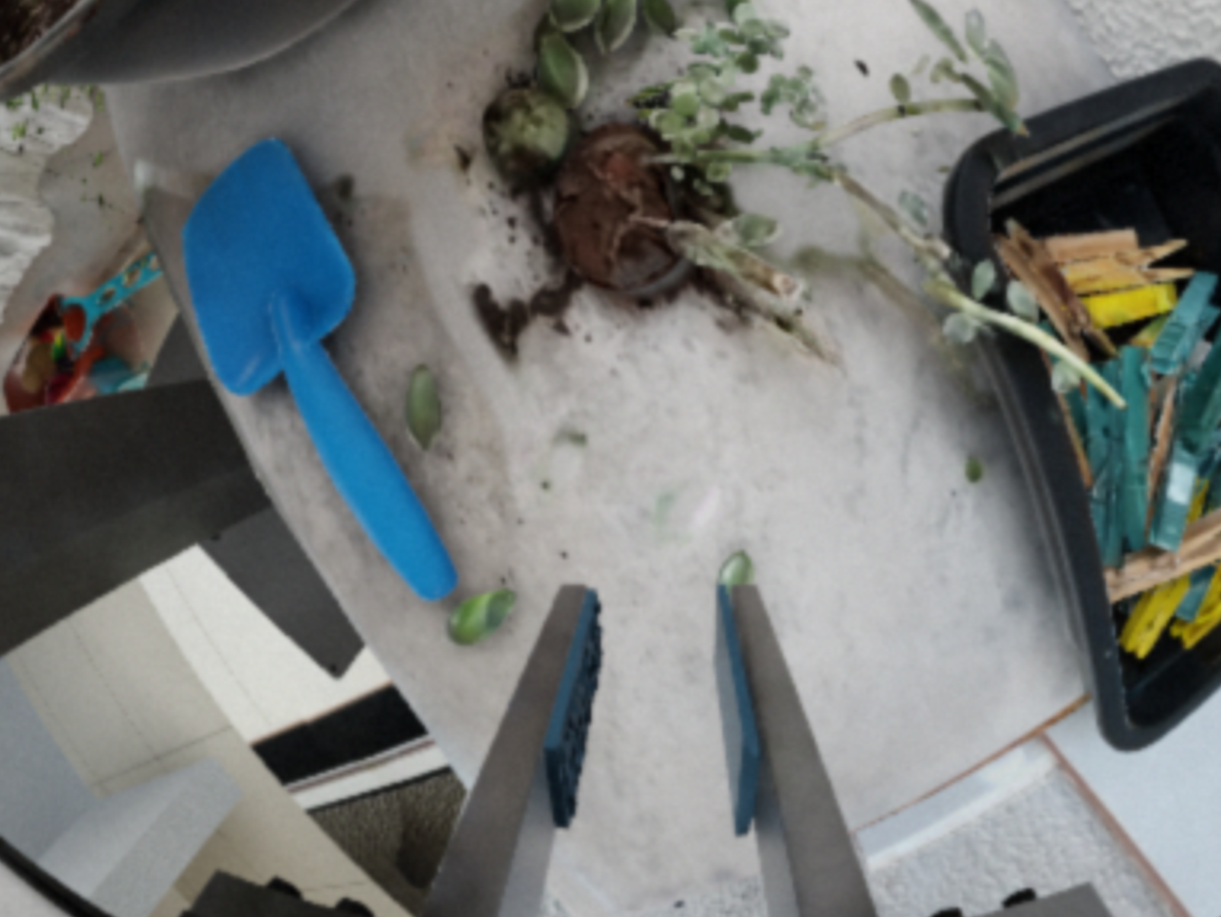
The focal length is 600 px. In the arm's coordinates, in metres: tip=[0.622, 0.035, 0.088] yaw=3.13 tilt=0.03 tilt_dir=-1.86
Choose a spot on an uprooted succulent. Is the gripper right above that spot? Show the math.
Uprooted succulent: at (608, 241)
Spot straight below the gripper: (660, 516)
Error right in the image: about -0.015 m
Error up in the image: about 0.090 m
Image right, in the arm's axes = (cos(yaw), sin(yaw)) = (cos(3.13), sin(3.13)) = (-1.000, 0.012)
Image up, in the arm's axes = (-sin(yaw), cos(yaw)) = (-0.012, -1.000)
Move = error right * image right + error up * image up = -0.015 * (-1.000, 0.012) + 0.090 * (-0.012, -1.000) = (0.014, -0.090) m
Goal = tip + move = (0.622, 0.035) + (0.014, -0.090) = (0.636, -0.055) m
Length of the move = sqrt(0.014^2 + (-0.090)^2) = 0.091 m
Lined up (within 0.02 m)? 0.091 >= 0.02, so no
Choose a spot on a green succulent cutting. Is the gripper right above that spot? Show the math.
Green succulent cutting: at (519, 135)
Spot straight below the gripper: (660, 516)
Error right in the image: about -0.047 m
Error up in the image: about 0.130 m
Image right, in the arm's axes = (cos(yaw), sin(yaw)) = (cos(3.13), sin(3.13)) = (-1.000, 0.012)
Image up, in the arm's axes = (-sin(yaw), cos(yaw)) = (-0.012, -1.000)
Move = error right * image right + error up * image up = -0.047 * (-1.000, 0.012) + 0.130 * (-0.012, -1.000) = (0.045, -0.131) m
Goal = tip + move = (0.622, 0.035) + (0.045, -0.131) = (0.667, -0.096) m
Length of the move = sqrt(0.045^2 + (-0.131)^2) = 0.139 m
Lined up (within 0.02 m)? 0.139 >= 0.02, so no
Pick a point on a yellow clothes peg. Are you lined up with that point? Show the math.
Yellow clothes peg: at (1120, 301)
Spot straight below the gripper: (660, 516)
Error right in the image: about 0.163 m
Error up in the image: about 0.084 m
Image right, in the arm's axes = (cos(yaw), sin(yaw)) = (cos(3.13), sin(3.13)) = (-1.000, 0.012)
Image up, in the arm's axes = (-sin(yaw), cos(yaw)) = (-0.012, -1.000)
Move = error right * image right + error up * image up = 0.163 * (-1.000, 0.012) + 0.084 * (-0.012, -1.000) = (-0.164, -0.082) m
Goal = tip + move = (0.622, 0.035) + (-0.164, -0.082) = (0.458, -0.047) m
Length of the move = sqrt((-0.164)^2 + (-0.082)^2) = 0.183 m
Lined up (within 0.02 m)? 0.183 >= 0.02, so no
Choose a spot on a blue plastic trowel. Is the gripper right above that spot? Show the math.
Blue plastic trowel: at (282, 241)
Spot straight below the gripper: (660, 516)
Error right in the image: about -0.143 m
Error up in the image: about 0.105 m
Image right, in the arm's axes = (cos(yaw), sin(yaw)) = (cos(3.13), sin(3.13)) = (-1.000, 0.012)
Image up, in the arm's axes = (-sin(yaw), cos(yaw)) = (-0.012, -1.000)
Move = error right * image right + error up * image up = -0.143 * (-1.000, 0.012) + 0.105 * (-0.012, -1.000) = (0.142, -0.107) m
Goal = tip + move = (0.622, 0.035) + (0.142, -0.107) = (0.764, -0.072) m
Length of the move = sqrt(0.142^2 + (-0.107)^2) = 0.178 m
Lined up (within 0.02 m)? 0.178 >= 0.02, so no
